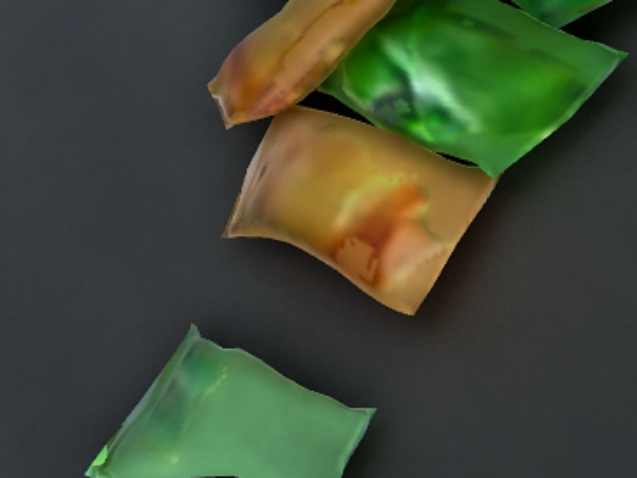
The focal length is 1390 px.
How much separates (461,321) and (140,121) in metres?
0.09

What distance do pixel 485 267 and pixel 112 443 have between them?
6.6 cm

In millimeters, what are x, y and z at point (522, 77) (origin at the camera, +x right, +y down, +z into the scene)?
(32, -25, 214)

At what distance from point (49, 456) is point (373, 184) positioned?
73 millimetres

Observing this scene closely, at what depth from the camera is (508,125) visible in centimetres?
21.3

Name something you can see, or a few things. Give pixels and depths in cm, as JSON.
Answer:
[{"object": "green candy", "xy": [480, 109], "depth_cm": 21.4}, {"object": "orange candy", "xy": [375, 235], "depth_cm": 21.1}]

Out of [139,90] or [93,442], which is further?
[139,90]

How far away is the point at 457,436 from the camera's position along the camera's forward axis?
198 millimetres

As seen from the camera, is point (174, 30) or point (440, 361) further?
point (174, 30)

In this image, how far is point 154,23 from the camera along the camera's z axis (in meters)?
0.29

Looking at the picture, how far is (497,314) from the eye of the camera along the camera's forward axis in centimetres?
20.5

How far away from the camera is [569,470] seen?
186mm

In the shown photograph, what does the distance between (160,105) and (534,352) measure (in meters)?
0.10

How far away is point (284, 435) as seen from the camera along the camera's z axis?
20.1cm

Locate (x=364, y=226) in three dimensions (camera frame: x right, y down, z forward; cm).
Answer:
(0.7, -0.2, 21.2)

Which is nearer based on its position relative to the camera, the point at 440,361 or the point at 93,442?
the point at 440,361

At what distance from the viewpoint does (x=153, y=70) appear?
0.28m

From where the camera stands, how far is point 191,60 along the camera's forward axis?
275 mm
